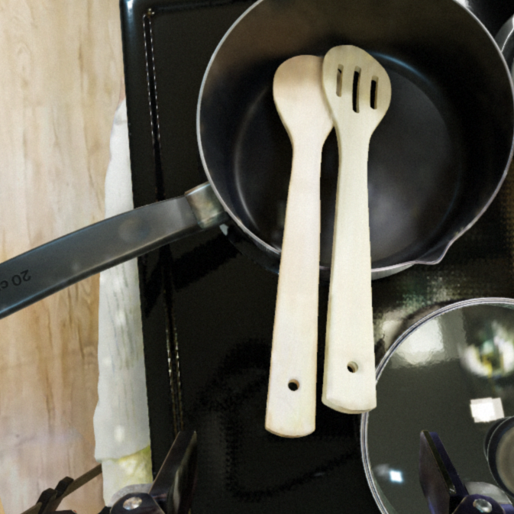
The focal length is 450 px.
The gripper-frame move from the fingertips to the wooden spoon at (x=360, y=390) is 2.5 cm to the right, 0.2 cm up and 3.5 cm forward.
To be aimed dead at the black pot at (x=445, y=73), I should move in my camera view up.
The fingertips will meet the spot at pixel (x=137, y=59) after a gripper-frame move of 15.4 cm to the left, 20.8 cm up and 24.7 cm forward.
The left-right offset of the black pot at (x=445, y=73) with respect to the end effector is 10.8 cm to the right.
